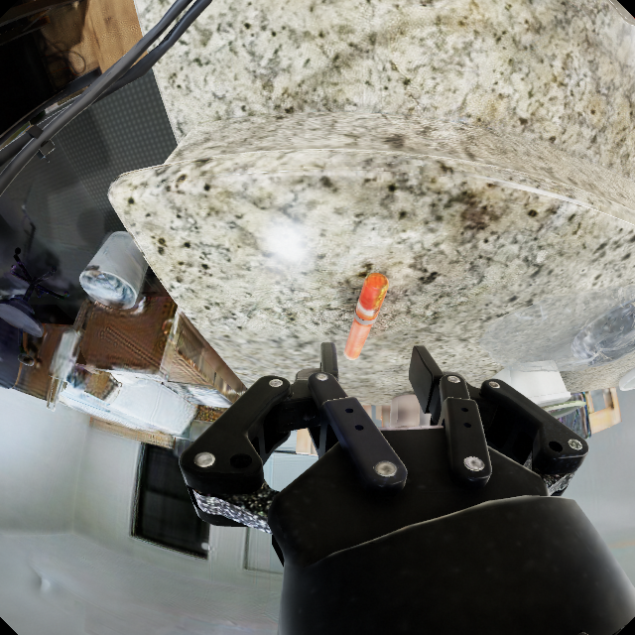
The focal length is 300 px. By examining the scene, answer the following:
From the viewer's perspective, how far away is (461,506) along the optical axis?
2.38 inches

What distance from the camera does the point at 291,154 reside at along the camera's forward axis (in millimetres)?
147

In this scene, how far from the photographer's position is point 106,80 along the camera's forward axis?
0.220 ft

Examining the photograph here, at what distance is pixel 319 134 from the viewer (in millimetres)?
186

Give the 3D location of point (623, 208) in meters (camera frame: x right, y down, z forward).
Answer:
(0.233, -0.083, 0.133)

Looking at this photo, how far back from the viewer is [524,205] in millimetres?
146

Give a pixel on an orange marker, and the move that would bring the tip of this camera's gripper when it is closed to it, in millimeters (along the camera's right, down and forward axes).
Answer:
(355, 337), offset (3, -6, 97)

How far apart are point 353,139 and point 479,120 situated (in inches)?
5.05

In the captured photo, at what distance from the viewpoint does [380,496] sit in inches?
2.59

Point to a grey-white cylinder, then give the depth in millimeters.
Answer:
(117, 273), 1311 millimeters

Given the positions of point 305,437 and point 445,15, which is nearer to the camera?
point 445,15

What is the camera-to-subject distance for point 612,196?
16.1cm

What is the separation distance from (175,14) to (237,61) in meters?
0.137

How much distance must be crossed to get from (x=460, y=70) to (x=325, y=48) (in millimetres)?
107

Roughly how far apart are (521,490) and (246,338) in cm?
29.6

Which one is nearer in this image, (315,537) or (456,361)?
(315,537)

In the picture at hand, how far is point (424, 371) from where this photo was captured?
5.60 inches

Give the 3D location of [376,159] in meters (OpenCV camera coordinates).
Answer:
(0.032, -0.085, 0.144)

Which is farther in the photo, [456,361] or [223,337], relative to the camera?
[456,361]
